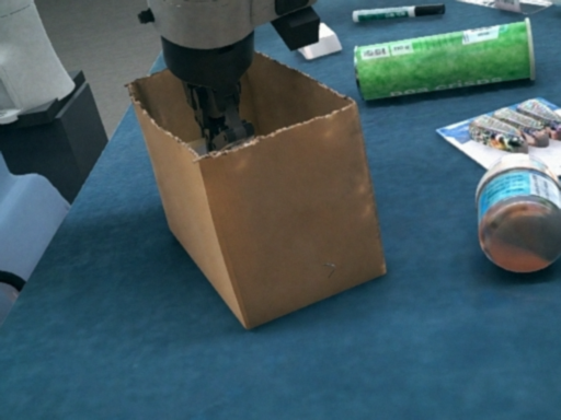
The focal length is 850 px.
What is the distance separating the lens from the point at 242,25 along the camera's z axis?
636mm

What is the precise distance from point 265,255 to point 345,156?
0.097 m

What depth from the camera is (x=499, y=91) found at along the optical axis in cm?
97.7

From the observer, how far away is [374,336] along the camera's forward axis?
634mm

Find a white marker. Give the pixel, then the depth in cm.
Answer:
(375, 15), 130.4 cm

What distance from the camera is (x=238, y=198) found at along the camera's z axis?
619mm

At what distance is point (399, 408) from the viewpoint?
0.562m

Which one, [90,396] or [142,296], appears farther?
[142,296]

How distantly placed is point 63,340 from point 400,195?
1.109 ft

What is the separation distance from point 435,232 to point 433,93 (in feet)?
1.049

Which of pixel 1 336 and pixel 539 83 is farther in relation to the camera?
pixel 539 83

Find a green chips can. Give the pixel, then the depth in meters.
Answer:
(388,73), 0.987 meters

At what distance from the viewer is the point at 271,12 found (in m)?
0.649

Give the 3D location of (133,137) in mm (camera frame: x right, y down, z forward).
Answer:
(-192, -95, 1107)

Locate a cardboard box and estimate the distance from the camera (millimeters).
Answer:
(305, 151), 628 millimeters

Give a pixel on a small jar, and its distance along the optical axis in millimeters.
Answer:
(531, 228), 626 millimeters

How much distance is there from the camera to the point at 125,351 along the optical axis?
0.687m

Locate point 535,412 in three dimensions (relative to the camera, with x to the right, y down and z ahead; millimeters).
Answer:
(159, 127, 532)

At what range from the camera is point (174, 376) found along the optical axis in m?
0.644

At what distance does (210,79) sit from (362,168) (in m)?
0.140

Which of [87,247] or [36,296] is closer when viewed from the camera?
[36,296]
